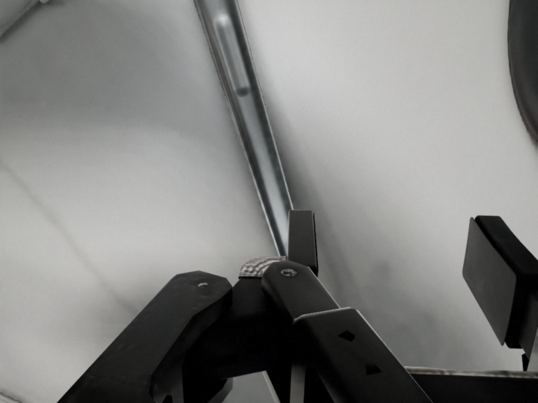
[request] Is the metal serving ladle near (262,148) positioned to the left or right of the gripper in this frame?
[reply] left
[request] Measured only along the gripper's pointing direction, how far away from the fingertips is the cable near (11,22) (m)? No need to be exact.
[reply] 0.13
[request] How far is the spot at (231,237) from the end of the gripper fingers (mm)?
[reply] 132
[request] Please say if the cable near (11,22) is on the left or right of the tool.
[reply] left
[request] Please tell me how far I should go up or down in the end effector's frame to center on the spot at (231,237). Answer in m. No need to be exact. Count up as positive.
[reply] -0.05
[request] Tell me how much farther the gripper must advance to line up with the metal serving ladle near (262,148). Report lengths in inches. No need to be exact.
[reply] 4
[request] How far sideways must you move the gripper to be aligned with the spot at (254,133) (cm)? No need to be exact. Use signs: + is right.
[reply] -5
